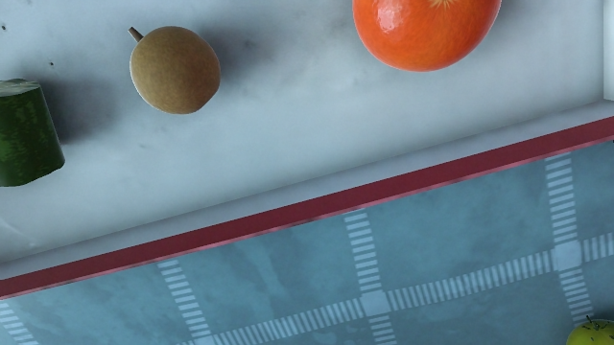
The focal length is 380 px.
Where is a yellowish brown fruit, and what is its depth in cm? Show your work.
Location: (164, 78)
Edge pixels: (130, 71), (220, 69)
Size in the image = sqrt((220 - 130)^2 + (71 - 69)^2) = 90 px
Real size ≈ 2.7 cm
Distance from the camera = focal length * real size / size in the image = 380 * 2.7 / 90 = 11.4 cm
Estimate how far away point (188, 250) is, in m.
0.139
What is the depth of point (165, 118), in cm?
15.2
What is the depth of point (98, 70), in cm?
14.5
